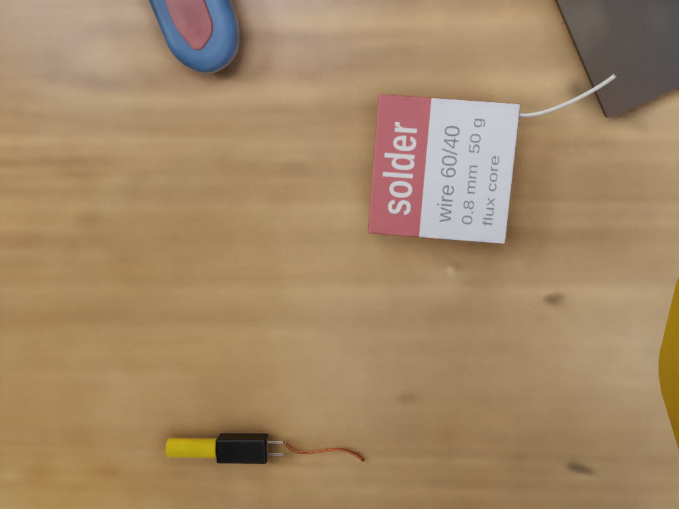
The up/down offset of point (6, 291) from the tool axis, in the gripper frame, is 3.3 inches down.
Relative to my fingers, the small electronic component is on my left.
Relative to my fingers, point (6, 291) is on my left.
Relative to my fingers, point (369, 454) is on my right.
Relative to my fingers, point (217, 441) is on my left.
